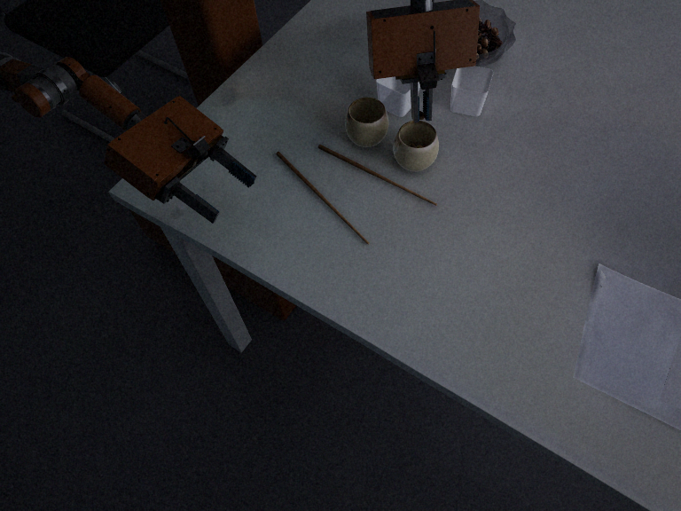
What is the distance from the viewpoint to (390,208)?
3.042ft

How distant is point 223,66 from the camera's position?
1173 millimetres

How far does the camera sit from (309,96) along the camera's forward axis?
1069 mm

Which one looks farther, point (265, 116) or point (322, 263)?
point (265, 116)

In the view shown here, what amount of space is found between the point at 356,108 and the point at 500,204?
306mm

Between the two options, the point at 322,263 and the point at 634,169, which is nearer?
the point at 322,263

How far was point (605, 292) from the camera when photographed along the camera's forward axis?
0.83 m

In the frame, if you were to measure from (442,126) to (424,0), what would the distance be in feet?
0.90

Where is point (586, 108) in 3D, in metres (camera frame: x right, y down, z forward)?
(0.454, -0.271, 1.022)

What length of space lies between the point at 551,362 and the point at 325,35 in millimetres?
788

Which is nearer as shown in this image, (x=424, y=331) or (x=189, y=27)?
(x=424, y=331)

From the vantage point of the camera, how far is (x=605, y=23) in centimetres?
113.9

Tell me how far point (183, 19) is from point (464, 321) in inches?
32.14

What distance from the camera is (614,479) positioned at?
701 mm

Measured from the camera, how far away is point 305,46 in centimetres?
114.2

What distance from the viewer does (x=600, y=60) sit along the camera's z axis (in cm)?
108.4

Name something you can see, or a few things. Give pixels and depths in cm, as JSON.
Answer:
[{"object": "plastic cup", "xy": [466, 97], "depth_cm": 98.5}, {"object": "loose sheet", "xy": [640, 318], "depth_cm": 80.8}, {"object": "cream ceramic cup", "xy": [422, 161], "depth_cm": 92.7}, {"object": "wooden chopstick", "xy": [299, 175], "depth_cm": 96.3}]

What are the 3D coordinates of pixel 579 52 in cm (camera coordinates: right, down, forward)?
(47.3, -40.1, 109.8)
